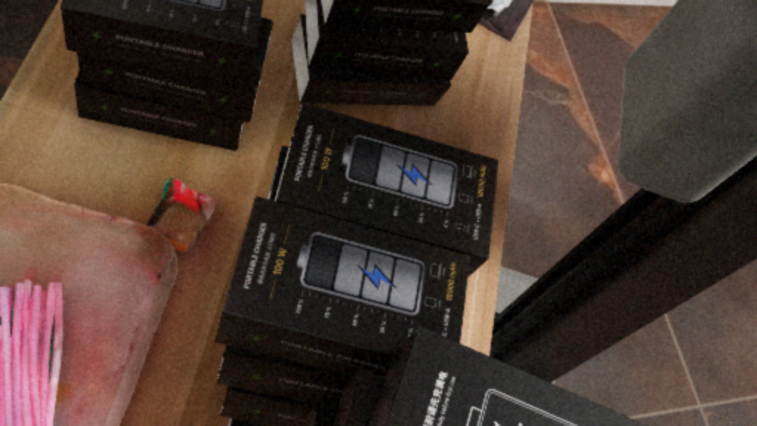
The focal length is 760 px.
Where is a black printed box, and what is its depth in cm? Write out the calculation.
Pixel: (373, 296)
Edges: (235, 269), (460, 332)
Size in the image = sqrt((460 - 235)^2 + (332 - 269)^2) = 234 px
Real size: about 17.8 cm
Distance from the camera = focal length * real size / size in the image = 760 * 17.8 / 234 = 57.8 cm
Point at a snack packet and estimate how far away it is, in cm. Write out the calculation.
Pixel: (178, 227)
Edges: (167, 239), (192, 189)
Size in the image = sqrt((192 - 167)^2 + (239 - 189)^2) = 56 px
Real size: about 6.1 cm
Distance from the camera = focal length * real size / size in the image = 760 * 6.1 / 56 = 82.8 cm
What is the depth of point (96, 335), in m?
0.71
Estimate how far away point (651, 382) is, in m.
1.74
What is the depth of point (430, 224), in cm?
62.8
